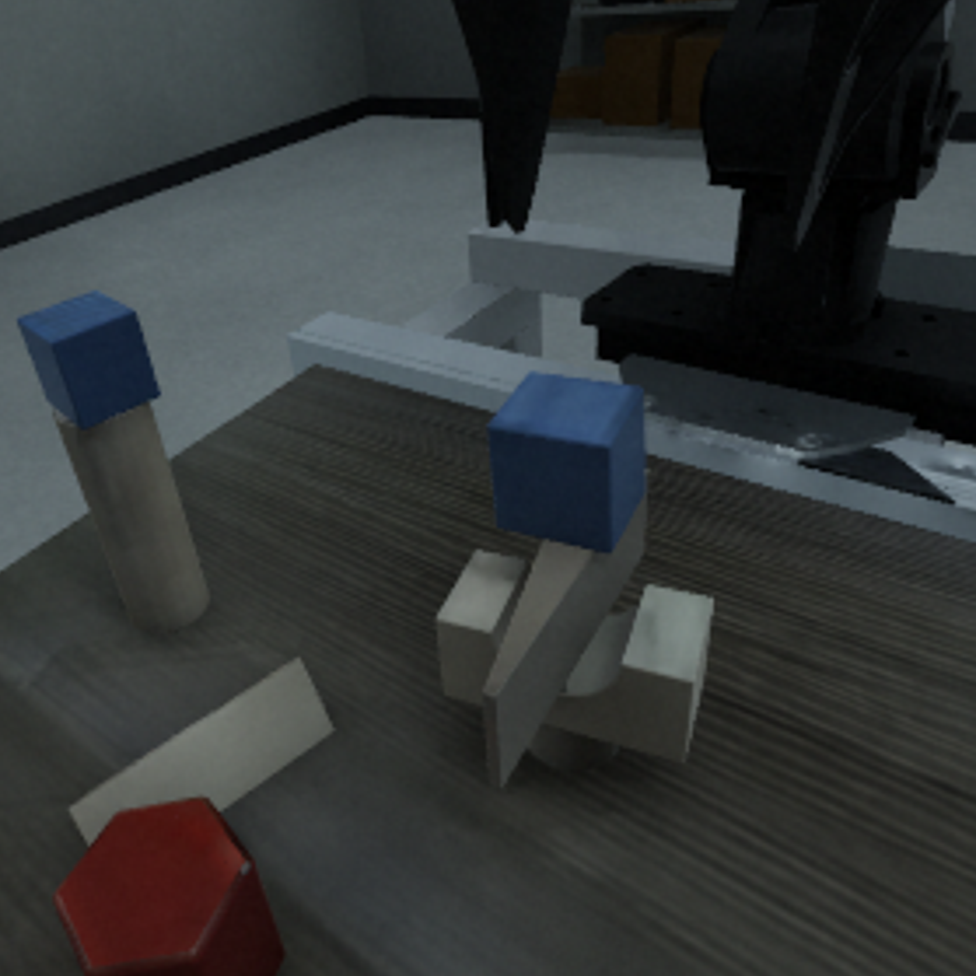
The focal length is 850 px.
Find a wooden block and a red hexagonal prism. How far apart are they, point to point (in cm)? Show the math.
Wooden block: at (613, 687), depth ≈ 19.8 cm
Red hexagonal prism: at (204, 918), depth ≈ 17.5 cm
Difference across the image ≈ 10.0 cm
Depth difference = 19.8 - 17.5 = 2.3 cm
Total distance = √(difference across the image² + depth difference²) = √(10.0² + 2.3²) = 10.3 cm
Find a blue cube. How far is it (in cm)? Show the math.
Location: (578, 488)
Edges: (555, 541), (577, 378)
Apparent span = √((577 - 555)² + (541 - 378)²) = 164 px
Actual span ≈ 4.0 cm
Depth = focal length · actual span / apparent span = 850 · 4.0 / 164 = 20.7 cm
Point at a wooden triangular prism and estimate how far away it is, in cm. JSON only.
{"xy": [264, 743], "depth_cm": 25.0}
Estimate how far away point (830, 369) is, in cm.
37.6
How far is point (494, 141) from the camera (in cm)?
22.1
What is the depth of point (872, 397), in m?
0.37
